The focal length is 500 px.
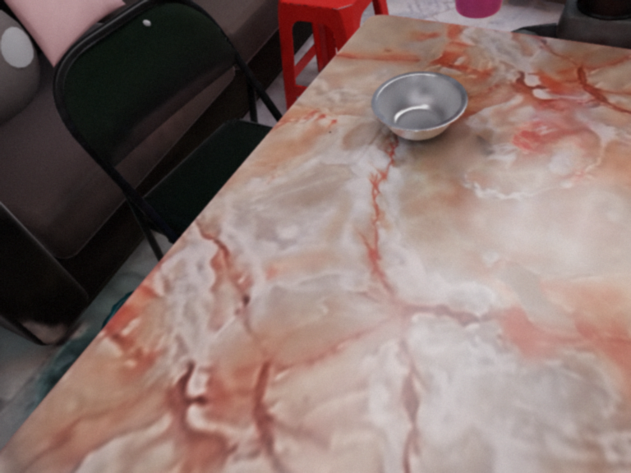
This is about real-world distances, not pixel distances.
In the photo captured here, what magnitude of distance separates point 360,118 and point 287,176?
147 mm

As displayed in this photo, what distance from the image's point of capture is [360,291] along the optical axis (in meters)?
0.545

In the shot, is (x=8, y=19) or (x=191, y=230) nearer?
(x=191, y=230)

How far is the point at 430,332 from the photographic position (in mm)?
503

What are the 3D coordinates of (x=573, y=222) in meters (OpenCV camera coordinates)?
(0.291, -0.015, 0.559)

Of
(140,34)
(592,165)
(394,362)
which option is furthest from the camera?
(140,34)

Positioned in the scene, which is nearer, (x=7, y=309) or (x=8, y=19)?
(x=7, y=309)

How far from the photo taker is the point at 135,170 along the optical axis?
1421mm

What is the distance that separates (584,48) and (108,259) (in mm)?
1299

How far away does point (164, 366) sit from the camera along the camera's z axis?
52.5 cm

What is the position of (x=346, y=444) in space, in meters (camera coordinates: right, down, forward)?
(0.028, 0.189, 0.450)

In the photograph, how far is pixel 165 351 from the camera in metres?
0.536

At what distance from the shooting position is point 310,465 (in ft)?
1.455

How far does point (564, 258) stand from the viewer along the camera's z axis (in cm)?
53.3

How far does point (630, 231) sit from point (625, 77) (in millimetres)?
284

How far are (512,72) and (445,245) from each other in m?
0.340

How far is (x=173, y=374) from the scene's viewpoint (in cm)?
51.8
